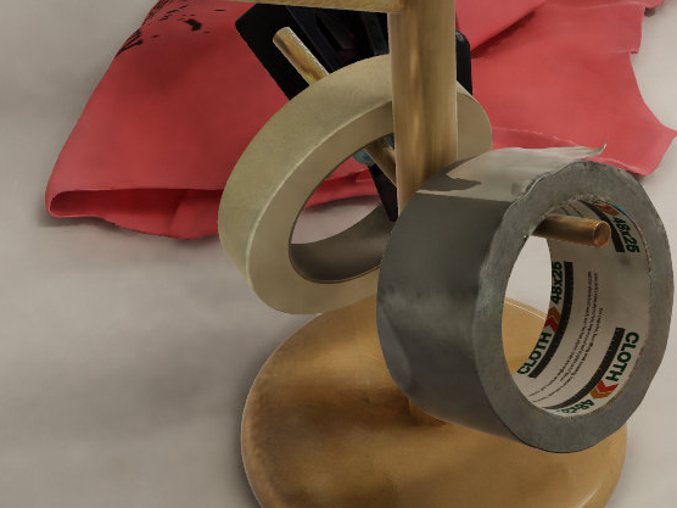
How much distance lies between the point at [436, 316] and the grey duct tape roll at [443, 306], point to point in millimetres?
approximately 5 mm

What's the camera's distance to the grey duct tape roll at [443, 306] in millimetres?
approximately 439 mm

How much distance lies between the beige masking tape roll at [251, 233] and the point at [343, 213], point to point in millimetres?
approximately 207 mm

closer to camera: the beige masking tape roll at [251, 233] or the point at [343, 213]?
the beige masking tape roll at [251, 233]

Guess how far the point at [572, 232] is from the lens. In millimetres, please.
approximately 433 mm

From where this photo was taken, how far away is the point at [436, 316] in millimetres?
approximately 442 mm

